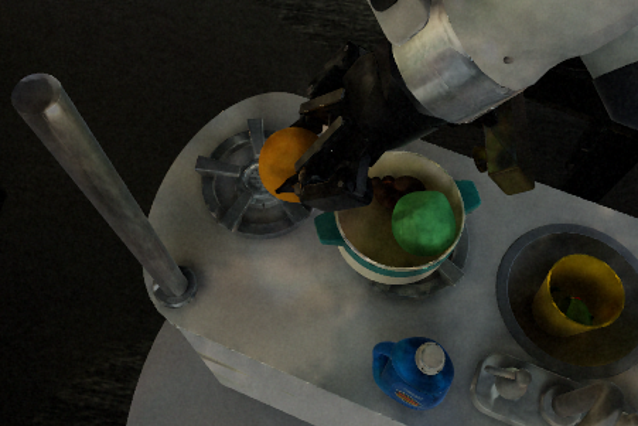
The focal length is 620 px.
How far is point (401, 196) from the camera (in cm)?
63.8
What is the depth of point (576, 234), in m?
0.674
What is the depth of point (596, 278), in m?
0.658
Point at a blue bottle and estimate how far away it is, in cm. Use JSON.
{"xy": [408, 391], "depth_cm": 54.1}
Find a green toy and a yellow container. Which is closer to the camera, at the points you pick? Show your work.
Green toy: at (430, 220), depth ~ 58.2 cm
Yellow container: at (589, 286), depth ~ 67.4 cm
Compare the depths: 58.2 < 67.4
Closer: green toy
